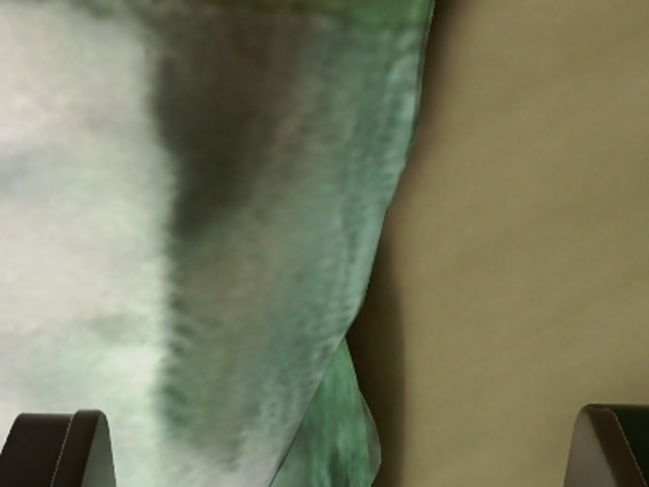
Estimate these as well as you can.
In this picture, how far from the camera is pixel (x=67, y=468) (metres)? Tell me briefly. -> The distance from the camera to pixel (x=67, y=468) is 0.065m.
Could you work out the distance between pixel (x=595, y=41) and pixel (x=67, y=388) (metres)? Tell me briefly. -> The vector from pixel (x=595, y=41) to pixel (x=67, y=388) has a length of 0.060m.
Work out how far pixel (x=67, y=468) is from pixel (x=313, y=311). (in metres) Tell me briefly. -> Measured point to point, pixel (x=67, y=468) and pixel (x=313, y=311) are 0.031m apart.
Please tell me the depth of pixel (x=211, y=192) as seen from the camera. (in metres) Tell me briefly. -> In camera coordinates, pixel (x=211, y=192) has a depth of 0.080m.
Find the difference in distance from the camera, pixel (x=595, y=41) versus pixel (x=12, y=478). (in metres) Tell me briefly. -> Compared with pixel (x=12, y=478), pixel (x=595, y=41) is farther from the lens by 0.025m.
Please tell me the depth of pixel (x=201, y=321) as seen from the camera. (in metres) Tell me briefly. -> The distance between the lens and pixel (x=201, y=321) is 0.086m.
